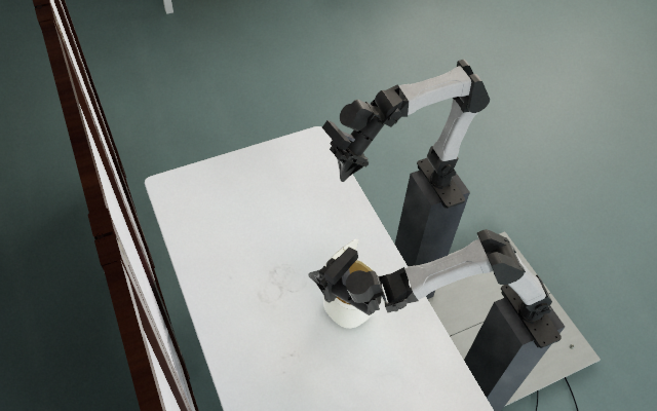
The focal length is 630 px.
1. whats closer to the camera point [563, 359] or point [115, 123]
Point [563, 359].
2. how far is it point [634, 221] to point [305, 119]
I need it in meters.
About 1.61 metres.
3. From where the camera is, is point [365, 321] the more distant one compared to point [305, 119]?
No.
